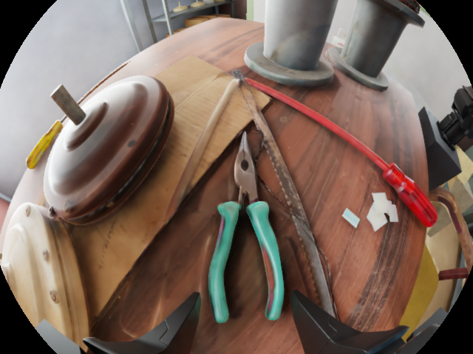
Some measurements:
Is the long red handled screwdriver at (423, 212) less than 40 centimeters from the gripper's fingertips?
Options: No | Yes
Yes

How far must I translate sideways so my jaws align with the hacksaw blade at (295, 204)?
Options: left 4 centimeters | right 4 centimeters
right 4 centimeters

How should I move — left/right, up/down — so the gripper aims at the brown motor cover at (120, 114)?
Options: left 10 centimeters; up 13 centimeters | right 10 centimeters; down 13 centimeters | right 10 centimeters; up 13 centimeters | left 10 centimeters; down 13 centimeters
left 10 centimeters; up 13 centimeters

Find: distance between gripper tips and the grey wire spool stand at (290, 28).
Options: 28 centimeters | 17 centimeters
28 centimeters

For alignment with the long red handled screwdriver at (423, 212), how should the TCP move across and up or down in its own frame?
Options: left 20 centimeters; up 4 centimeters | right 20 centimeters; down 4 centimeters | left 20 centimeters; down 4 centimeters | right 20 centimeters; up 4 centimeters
right 20 centimeters; up 4 centimeters

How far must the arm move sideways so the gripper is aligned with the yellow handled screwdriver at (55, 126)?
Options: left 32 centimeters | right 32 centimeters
left 32 centimeters

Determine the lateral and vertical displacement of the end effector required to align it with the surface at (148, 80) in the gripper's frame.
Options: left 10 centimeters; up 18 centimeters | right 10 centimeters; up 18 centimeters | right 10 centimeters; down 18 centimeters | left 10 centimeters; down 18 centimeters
left 10 centimeters; up 18 centimeters

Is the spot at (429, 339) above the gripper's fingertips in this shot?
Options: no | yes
no

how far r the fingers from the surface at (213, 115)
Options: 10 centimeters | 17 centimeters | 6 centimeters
17 centimeters

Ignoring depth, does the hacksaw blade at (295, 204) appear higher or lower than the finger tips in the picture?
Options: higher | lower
higher

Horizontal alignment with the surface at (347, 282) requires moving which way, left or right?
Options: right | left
right

